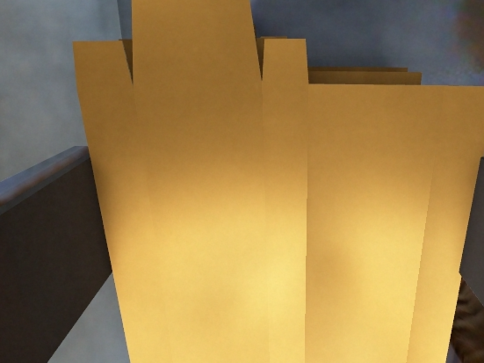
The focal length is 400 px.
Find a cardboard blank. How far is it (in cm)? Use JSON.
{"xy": [357, 284], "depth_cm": 10.2}
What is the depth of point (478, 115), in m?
0.081
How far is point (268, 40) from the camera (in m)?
0.083
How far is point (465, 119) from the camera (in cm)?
8.2
